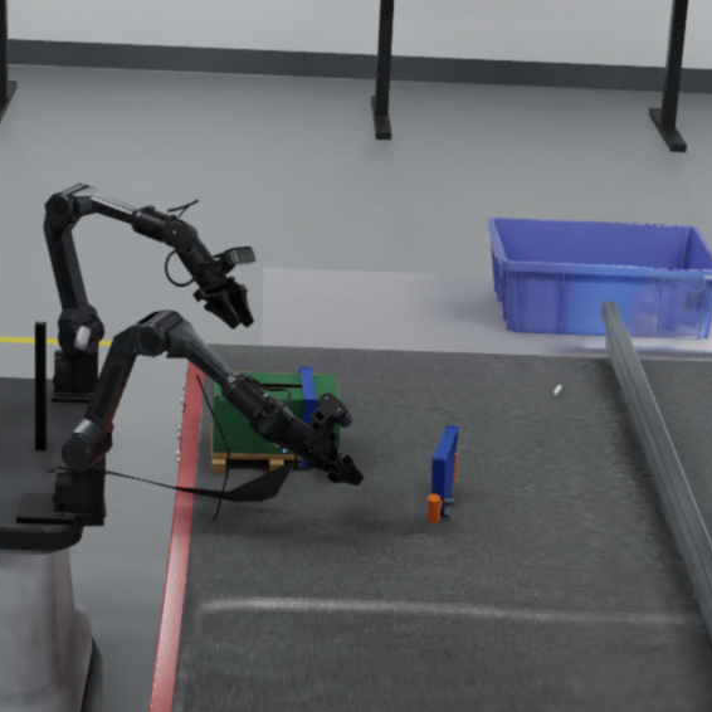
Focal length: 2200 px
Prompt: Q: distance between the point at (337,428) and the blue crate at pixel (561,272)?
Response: 112 cm.

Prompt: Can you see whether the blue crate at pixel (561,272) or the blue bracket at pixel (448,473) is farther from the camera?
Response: The blue crate.

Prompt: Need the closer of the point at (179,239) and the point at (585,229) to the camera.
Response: The point at (179,239).

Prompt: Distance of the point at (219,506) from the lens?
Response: 402 cm.

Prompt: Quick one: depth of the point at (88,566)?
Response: 559 cm.

